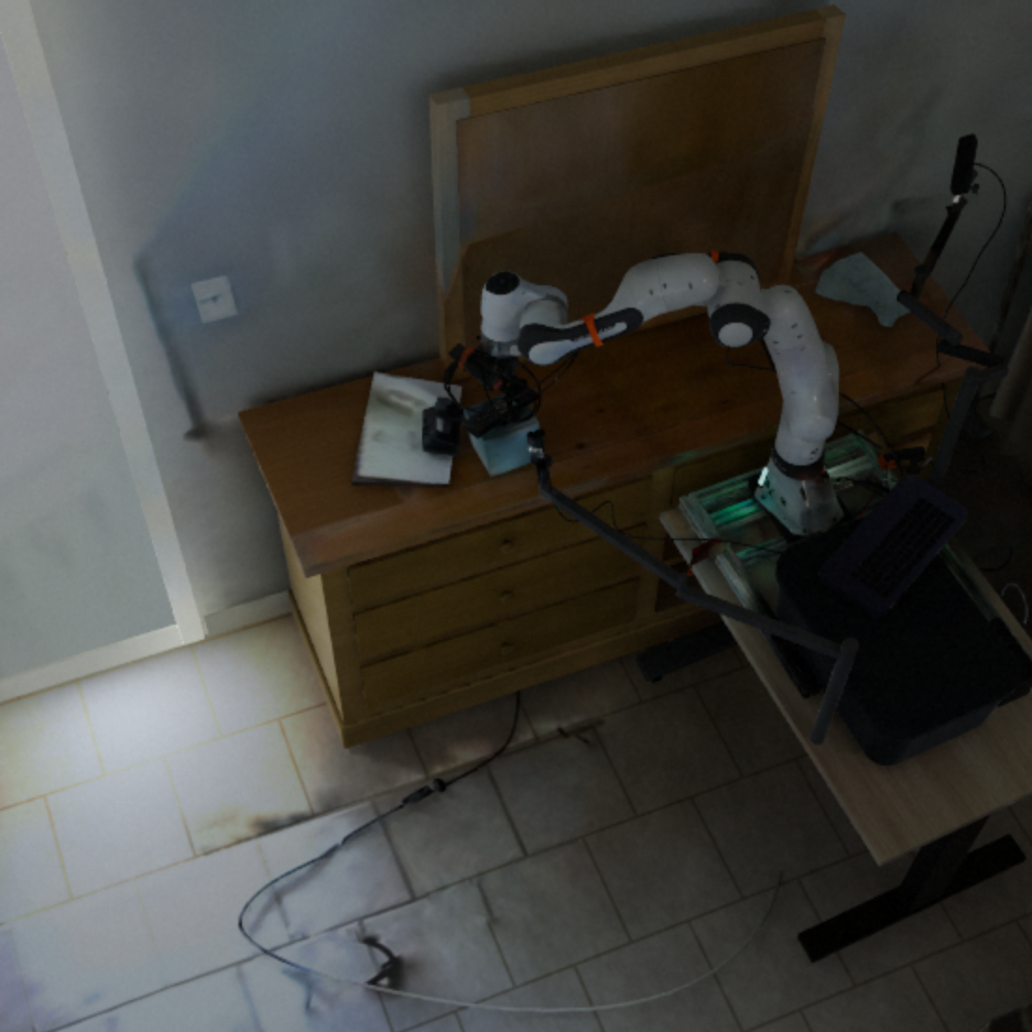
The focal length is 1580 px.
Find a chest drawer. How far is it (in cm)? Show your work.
Location: (379, 676)
Endpoints: (362, 687), (637, 596)
Span in the image = sqrt((637 - 362)^2 + (687 - 596)^2) = 290 px
True span ≈ 75.1 cm
Depth = focal length * true span / span in the image = 1580 * 75.1 / 290 = 409.2 cm
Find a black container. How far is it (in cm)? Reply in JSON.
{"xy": [937, 629], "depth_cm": 336.9}
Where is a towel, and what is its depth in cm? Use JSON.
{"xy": [875, 284], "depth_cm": 402.7}
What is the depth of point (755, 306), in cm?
318.7
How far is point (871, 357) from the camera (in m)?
3.89
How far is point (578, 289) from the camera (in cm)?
368.9
